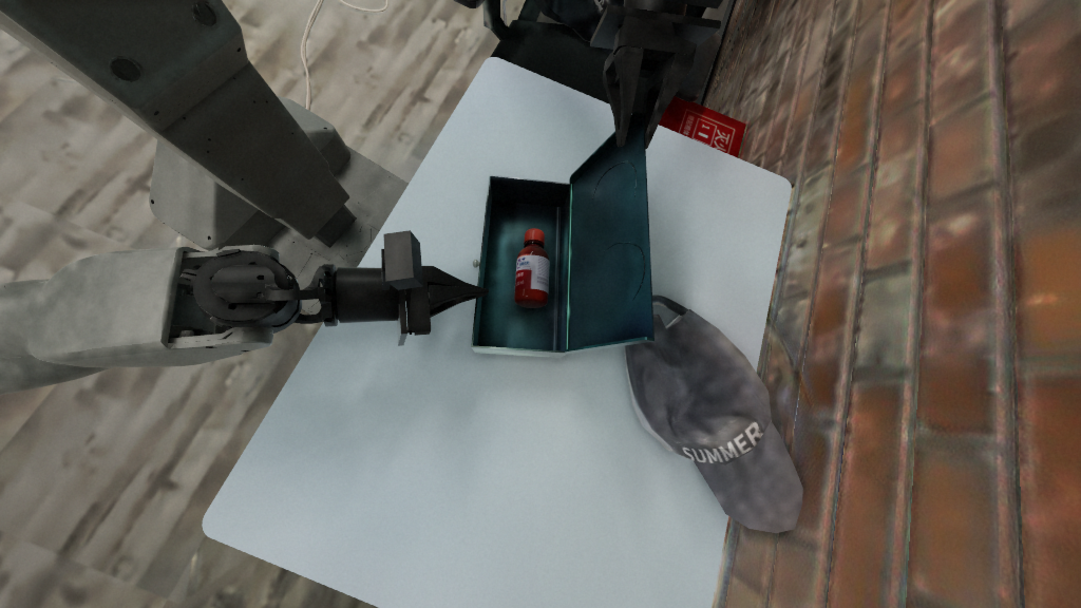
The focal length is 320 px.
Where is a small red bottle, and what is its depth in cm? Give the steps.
Position in the image: (534, 271)
Opposite edges: (530, 308), (533, 239)
Size in the image = √((533 - 530)² + (308 - 239)²) = 69 px
True size ≈ 9.7 cm
Distance = focal length · true size / size in the image = 320 · 9.7 / 69 = 45.0 cm
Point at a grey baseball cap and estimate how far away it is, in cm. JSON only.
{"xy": [738, 448], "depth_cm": 32.0}
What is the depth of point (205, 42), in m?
0.438
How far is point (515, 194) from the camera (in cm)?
48.8
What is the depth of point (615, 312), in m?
0.327
